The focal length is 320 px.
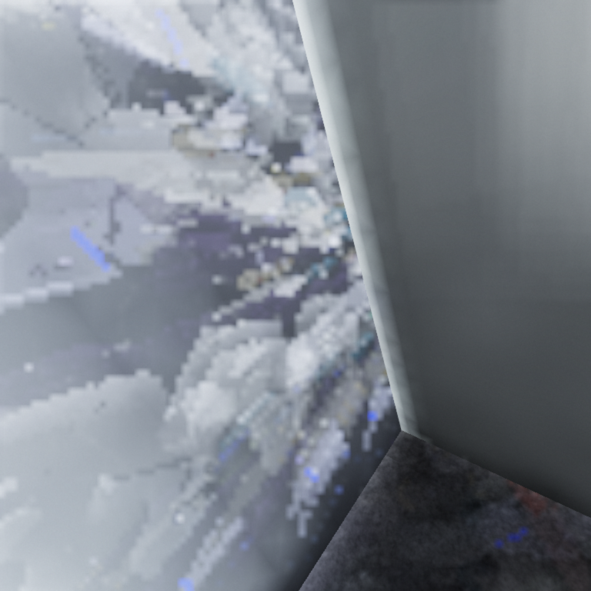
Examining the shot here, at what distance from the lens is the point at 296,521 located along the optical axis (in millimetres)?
918

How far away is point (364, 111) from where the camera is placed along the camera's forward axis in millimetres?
705

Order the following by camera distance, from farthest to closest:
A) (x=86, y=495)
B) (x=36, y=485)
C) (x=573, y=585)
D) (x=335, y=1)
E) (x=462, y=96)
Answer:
(x=573, y=585), (x=335, y=1), (x=462, y=96), (x=86, y=495), (x=36, y=485)

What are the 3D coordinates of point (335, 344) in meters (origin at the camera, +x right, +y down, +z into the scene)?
(0.117, 0.142, 0.935)

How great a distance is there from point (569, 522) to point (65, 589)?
1218 millimetres

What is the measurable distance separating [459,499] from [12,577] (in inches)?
44.46

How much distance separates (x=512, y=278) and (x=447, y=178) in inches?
10.03

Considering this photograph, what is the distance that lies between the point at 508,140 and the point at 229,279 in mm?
568

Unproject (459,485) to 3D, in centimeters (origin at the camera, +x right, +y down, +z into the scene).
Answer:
(54.5, 63.3, 107.7)

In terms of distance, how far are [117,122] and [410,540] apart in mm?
1289

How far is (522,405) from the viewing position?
2.786 feet

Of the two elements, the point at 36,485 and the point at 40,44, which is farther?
the point at 36,485

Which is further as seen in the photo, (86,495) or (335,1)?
(335,1)

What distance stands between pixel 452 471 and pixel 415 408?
23.4cm

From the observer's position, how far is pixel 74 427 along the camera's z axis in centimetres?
50.2

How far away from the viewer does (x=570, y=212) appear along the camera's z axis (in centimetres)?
56.1

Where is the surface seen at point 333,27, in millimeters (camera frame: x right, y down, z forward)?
(77, -543, 653)

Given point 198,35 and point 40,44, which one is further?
point 198,35

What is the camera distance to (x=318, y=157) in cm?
78.8

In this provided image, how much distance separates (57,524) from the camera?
504 millimetres

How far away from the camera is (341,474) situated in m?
1.046

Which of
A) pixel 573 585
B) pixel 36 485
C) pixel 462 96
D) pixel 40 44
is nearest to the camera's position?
pixel 40 44

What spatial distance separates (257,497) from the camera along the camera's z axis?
2.617ft
